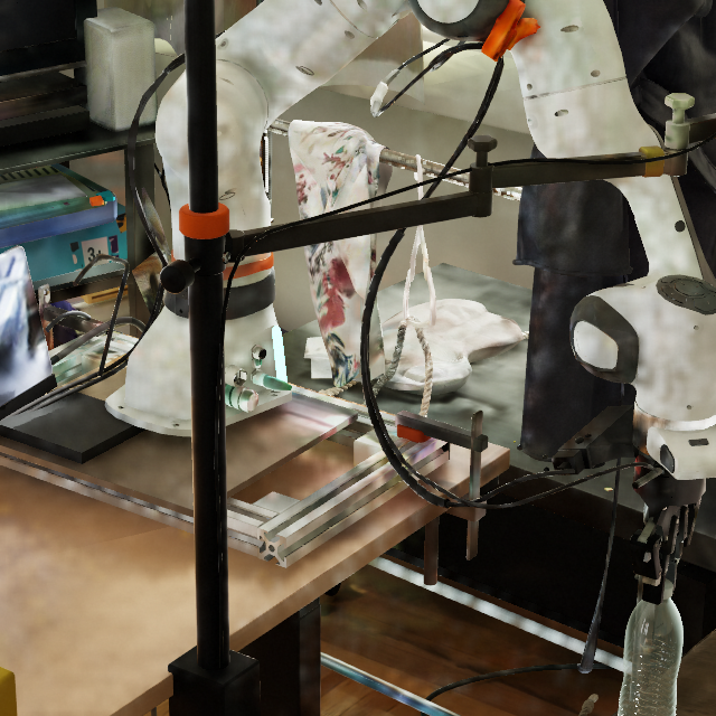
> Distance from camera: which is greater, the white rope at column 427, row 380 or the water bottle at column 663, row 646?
The white rope
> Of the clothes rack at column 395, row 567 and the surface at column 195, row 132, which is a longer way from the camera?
The clothes rack at column 395, row 567
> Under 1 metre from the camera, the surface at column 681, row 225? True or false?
False
